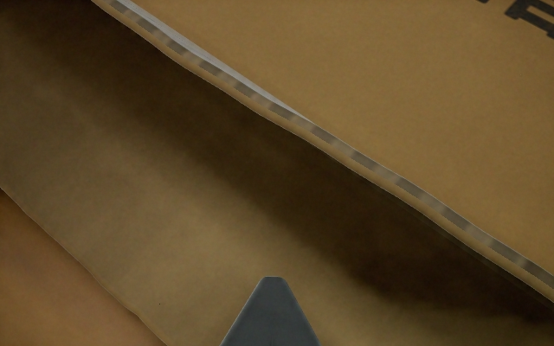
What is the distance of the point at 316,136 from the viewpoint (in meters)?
0.09

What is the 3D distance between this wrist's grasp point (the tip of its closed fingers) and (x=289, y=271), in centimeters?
2.1

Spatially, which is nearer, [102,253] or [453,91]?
[102,253]

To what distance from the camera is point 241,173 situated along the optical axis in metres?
0.15

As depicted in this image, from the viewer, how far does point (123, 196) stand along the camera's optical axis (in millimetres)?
147

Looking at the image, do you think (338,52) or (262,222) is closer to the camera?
(262,222)

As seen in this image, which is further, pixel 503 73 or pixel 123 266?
pixel 503 73

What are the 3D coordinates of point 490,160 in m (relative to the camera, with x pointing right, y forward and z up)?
(0.054, 0.146, 0.003)

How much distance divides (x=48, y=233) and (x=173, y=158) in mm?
36

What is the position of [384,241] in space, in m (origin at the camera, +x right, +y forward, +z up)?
(0.026, 0.141, -0.017)

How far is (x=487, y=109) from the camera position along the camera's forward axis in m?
0.15

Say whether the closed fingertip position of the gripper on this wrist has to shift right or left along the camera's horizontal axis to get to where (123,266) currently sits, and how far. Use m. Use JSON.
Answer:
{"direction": "left", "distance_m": 0.035}

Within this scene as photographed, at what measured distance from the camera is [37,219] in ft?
0.47

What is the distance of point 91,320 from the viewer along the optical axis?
134 millimetres

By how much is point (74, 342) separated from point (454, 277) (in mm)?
89

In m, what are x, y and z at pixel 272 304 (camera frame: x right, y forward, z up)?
(-0.001, 0.096, -0.022)

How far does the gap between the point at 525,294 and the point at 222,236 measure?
73 mm

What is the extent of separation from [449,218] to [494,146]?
79 millimetres

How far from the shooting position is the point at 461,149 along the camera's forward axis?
0.15 meters

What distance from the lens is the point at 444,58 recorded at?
164mm

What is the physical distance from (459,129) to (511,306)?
1.82 inches

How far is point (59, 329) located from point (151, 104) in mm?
65

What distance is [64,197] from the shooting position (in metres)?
0.15

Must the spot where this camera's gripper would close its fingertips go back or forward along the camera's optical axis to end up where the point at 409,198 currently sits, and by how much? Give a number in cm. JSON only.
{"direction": "back", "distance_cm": 3.7}

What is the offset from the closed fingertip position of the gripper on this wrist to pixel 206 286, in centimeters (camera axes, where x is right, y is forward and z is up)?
(-1.5, 1.8, -0.1)
